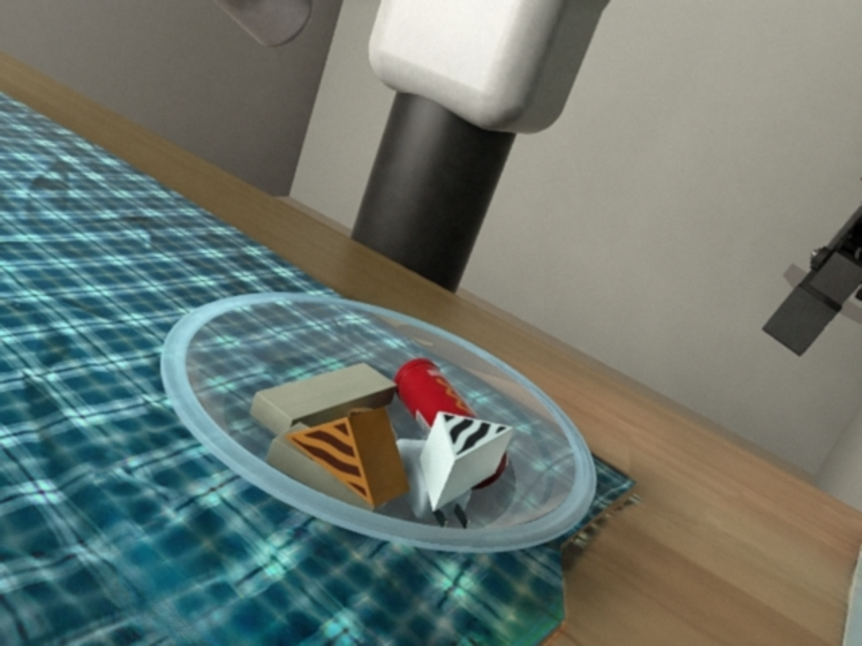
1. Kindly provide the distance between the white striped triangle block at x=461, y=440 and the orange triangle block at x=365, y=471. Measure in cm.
The distance separating the white striped triangle block at x=461, y=440 and the orange triangle block at x=365, y=471 is roughly 4.5 cm.
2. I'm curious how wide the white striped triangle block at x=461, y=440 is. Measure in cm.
Side to side, the width of the white striped triangle block at x=461, y=440 is about 3.6 cm.
